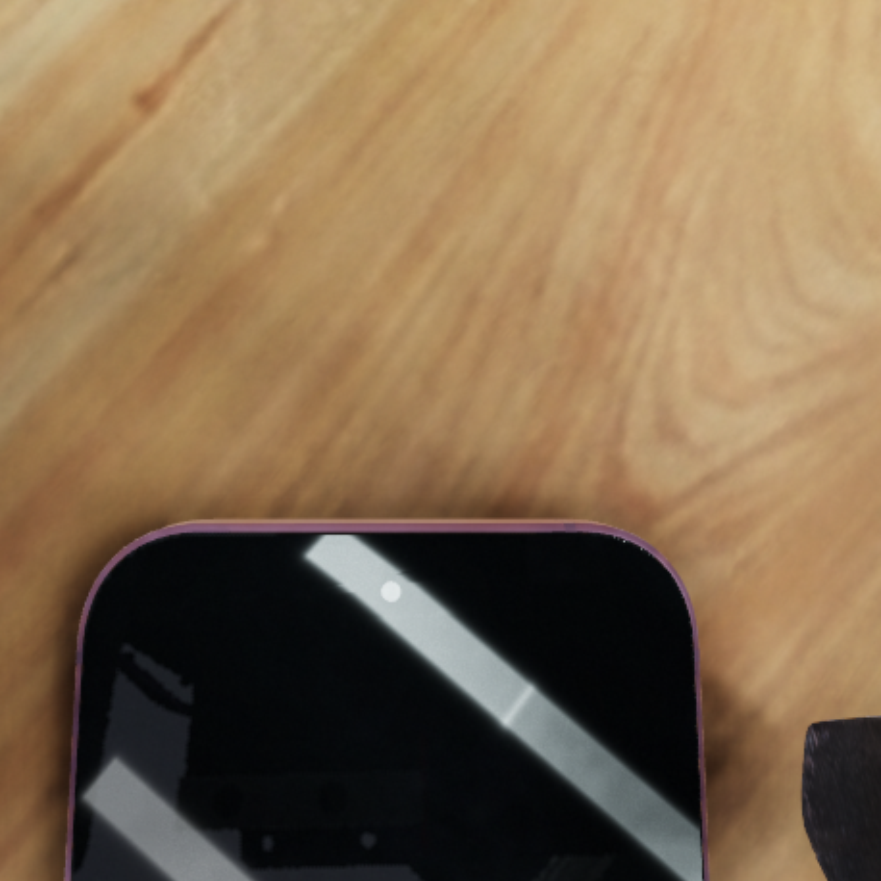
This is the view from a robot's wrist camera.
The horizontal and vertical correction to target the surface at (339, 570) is 5 millimetres left and 13 millimetres up.
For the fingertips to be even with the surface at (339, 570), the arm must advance 6 millimetres.
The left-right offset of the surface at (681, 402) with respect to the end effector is 38 millimetres right.
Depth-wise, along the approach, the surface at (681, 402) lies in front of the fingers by 23 millimetres.
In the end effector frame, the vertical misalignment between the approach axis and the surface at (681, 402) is 27 millimetres up.
